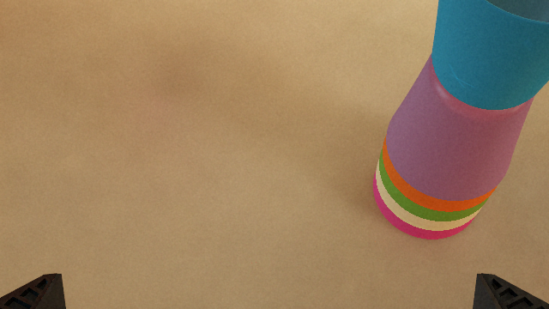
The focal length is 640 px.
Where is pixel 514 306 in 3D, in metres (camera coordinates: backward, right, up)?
(-0.154, 0.058, -0.037)

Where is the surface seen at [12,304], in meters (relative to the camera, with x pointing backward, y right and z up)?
(-0.155, -0.064, -0.036)

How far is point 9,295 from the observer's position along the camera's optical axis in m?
0.16

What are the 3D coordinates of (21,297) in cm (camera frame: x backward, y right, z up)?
(-15.6, -6.2, -3.5)

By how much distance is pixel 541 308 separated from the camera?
15.3 centimetres

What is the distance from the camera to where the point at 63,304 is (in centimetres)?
16.8

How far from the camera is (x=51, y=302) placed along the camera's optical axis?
0.16 metres

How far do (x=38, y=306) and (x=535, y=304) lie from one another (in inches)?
4.68

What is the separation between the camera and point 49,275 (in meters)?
0.17

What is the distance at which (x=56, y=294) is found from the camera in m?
0.16

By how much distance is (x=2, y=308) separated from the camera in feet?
0.50

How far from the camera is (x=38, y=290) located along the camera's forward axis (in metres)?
0.16

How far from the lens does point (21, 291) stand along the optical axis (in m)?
0.16
